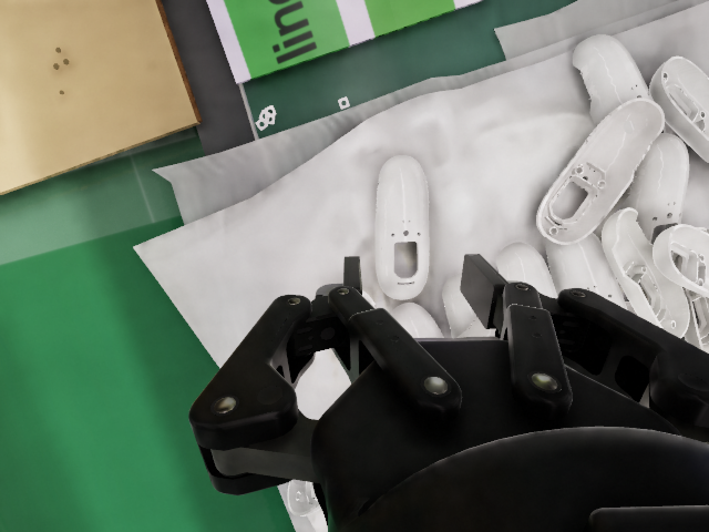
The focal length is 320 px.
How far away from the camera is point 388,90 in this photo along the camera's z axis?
22.3 cm

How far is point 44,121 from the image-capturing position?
0.215 metres

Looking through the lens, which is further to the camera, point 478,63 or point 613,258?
point 478,63

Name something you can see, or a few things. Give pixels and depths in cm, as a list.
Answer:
- white plastic housing (614, 178): 20.8 cm
- grey sheet (548, 28): 21.8 cm

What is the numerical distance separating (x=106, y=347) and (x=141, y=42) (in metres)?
0.227

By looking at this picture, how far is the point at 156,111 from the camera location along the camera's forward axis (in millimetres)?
215

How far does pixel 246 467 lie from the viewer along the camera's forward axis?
0.076 meters

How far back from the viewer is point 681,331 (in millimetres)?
214

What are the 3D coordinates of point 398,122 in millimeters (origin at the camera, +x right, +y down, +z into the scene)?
(29, -95, 211)

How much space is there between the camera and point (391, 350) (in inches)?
3.33

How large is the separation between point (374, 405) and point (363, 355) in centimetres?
2.7

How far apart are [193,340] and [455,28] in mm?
304

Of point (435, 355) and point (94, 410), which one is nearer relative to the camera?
point (435, 355)

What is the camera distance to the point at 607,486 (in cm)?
3.4

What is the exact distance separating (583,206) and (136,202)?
0.323 m

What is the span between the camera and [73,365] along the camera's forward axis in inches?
10.16

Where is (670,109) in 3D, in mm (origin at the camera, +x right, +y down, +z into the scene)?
(202, -100, 203)
